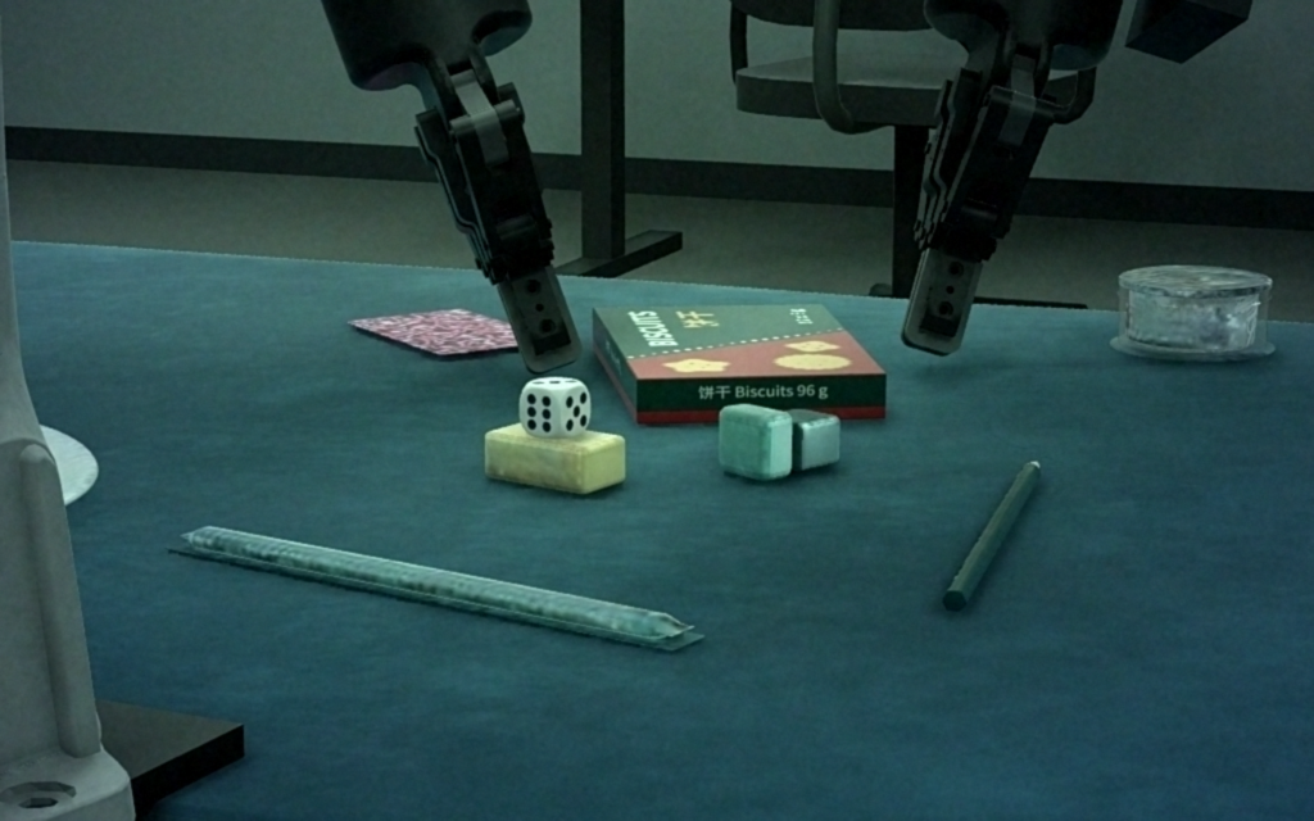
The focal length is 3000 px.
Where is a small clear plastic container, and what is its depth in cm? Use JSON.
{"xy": [1227, 334], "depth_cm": 119.1}
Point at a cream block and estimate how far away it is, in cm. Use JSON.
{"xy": [529, 461], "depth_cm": 98.8}
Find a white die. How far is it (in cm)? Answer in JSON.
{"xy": [551, 398], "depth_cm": 98.0}
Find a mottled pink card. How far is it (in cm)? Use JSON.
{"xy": [448, 327], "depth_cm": 125.0}
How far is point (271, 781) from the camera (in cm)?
70.8
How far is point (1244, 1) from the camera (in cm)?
114.0
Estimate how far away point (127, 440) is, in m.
1.058
